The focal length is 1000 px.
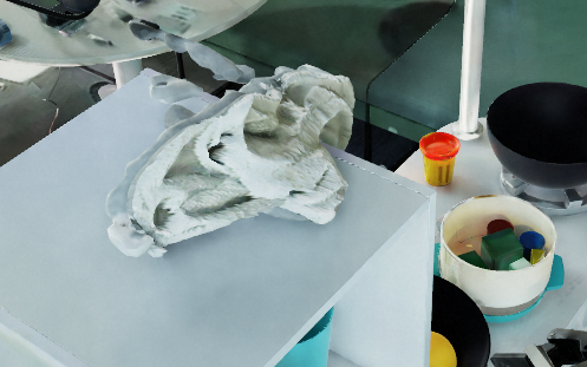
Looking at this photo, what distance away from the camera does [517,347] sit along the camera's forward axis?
1.060 m

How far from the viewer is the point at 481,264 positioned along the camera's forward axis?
1076 millimetres

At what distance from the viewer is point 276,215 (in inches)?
26.51

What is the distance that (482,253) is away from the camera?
3.607ft

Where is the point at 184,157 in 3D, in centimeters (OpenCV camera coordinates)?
(-7.1, -1.7, 65.3)

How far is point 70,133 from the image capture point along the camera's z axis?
766mm

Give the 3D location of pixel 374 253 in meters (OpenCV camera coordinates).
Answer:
(0.053, 0.045, 0.645)

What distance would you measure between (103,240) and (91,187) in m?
0.059

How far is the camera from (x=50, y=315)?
2.040 feet

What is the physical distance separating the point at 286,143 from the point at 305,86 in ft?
0.215

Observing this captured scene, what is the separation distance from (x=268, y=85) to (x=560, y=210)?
0.609 meters

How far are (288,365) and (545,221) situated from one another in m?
0.424

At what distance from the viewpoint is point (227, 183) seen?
0.661 m

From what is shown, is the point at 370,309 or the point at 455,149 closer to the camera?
the point at 370,309

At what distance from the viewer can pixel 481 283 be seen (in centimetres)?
104.4

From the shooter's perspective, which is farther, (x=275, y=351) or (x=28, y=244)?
(x=28, y=244)

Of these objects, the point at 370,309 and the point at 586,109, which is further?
the point at 586,109

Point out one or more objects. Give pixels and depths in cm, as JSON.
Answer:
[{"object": "towel", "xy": [261, 126], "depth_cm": 67.3}, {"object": "black bowl", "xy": [549, 137], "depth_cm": 128.4}]
